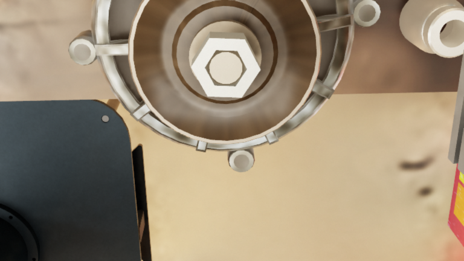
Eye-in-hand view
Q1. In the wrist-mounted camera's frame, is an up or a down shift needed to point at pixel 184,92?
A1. Down.

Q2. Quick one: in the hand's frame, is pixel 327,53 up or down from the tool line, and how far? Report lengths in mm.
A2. 33 mm down.

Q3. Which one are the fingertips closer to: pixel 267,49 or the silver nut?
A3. The silver nut.

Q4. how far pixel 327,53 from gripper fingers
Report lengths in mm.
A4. Approx. 164 mm.

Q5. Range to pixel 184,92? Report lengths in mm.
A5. Approx. 224 mm.

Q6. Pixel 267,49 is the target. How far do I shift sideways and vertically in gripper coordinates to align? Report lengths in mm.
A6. 21 mm right and 21 mm down.

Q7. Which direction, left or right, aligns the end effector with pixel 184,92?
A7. Left.

